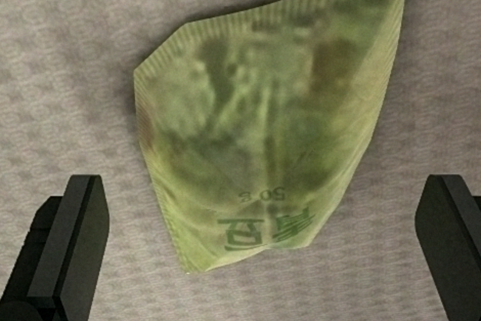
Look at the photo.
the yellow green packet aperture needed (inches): 3.0
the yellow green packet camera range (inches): 5.3
